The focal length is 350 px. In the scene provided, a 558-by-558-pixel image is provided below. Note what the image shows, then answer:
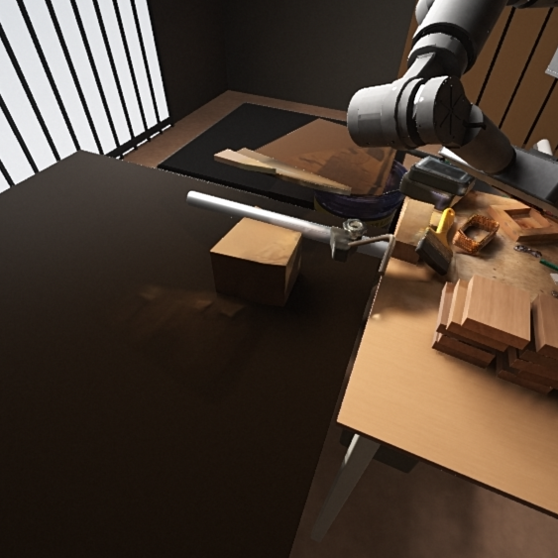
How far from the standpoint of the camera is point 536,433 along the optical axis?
0.415 m

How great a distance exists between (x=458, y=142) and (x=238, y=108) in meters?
1.973

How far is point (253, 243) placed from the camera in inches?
26.58

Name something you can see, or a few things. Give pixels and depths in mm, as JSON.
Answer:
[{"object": "wood block", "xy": [406, 252], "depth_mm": 589}, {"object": "yellow-handled paint brush", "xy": [441, 255], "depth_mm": 576}, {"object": "pale wooden board", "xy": [288, 176], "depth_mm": 946}]

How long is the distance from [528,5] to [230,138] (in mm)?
1483

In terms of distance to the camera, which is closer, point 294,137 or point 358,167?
point 358,167

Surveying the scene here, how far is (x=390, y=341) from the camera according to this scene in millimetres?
495

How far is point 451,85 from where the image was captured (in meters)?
0.318

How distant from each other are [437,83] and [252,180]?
49.23 inches

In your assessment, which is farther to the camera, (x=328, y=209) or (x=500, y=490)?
(x=328, y=209)

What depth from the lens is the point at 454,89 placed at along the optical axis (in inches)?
12.77

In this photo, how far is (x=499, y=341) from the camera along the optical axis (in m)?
0.415

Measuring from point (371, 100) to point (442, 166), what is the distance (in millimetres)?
406

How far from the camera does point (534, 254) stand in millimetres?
617

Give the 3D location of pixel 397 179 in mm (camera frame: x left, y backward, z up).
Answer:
(-352, -1012, 295)

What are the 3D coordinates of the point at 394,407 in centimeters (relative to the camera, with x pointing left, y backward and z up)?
(-14.1, -43.2, -15.3)

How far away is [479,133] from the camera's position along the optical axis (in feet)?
1.142

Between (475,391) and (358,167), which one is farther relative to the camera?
(358,167)
